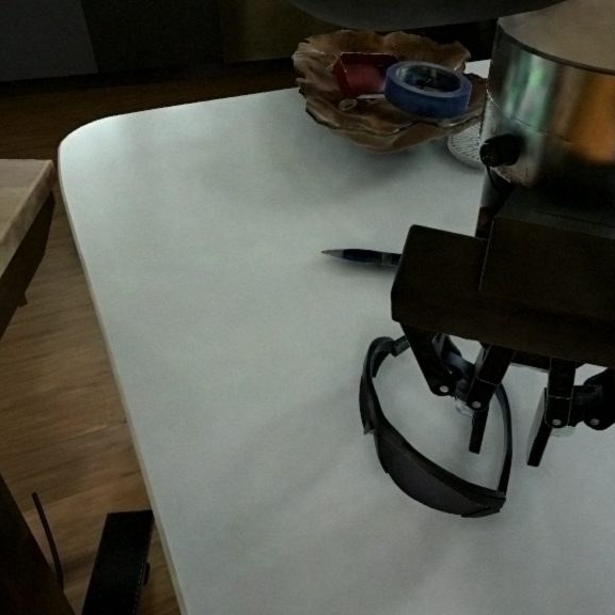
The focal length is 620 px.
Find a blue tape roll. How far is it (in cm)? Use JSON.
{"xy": [427, 108], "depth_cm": 66.6}
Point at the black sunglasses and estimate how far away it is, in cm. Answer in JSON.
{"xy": [424, 475], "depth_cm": 33.5}
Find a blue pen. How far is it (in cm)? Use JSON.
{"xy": [365, 255], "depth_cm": 52.0}
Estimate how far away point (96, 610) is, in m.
0.887
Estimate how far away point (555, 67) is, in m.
0.195
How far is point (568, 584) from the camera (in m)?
0.329
